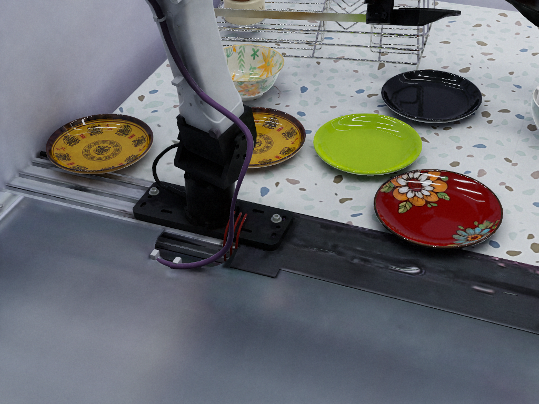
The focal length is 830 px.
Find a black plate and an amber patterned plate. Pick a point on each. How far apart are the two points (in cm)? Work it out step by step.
Black plate: at (422, 105), depth ≈ 126.7 cm
Amber patterned plate: at (77, 139), depth ≈ 121.5 cm
Gap across the image ≈ 51.7 cm
Depth gap = 126.7 - 121.5 = 5.2 cm
Total distance = √(gap across the image² + depth gap²) = √(51.7² + 5.2²) = 52.0 cm
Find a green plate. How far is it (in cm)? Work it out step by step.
Position in the image: (392, 142)
Opposite edges: (313, 144), (422, 144)
Apparent size = 422 - 313 = 109 px
Actual size ≈ 15.1 cm
Distance = focal length × actual size / apparent size = 830 × 15.1 / 109 = 115.0 cm
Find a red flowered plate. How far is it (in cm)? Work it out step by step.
Position in the image: (457, 221)
Opposite edges: (374, 209), (502, 209)
Apparent size = 502 - 374 = 128 px
Actual size ≈ 15.9 cm
Distance = focal length × actual size / apparent size = 830 × 15.9 / 128 = 103.1 cm
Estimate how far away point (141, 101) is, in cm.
130.4
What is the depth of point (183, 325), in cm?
91.1
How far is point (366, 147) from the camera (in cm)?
117.8
